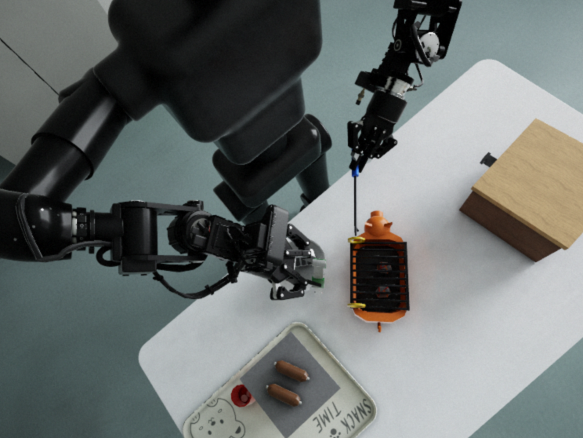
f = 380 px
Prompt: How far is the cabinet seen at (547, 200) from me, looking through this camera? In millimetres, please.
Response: 805

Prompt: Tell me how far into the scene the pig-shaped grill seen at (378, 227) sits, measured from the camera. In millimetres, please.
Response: 883

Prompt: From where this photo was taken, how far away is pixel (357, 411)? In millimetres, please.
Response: 812

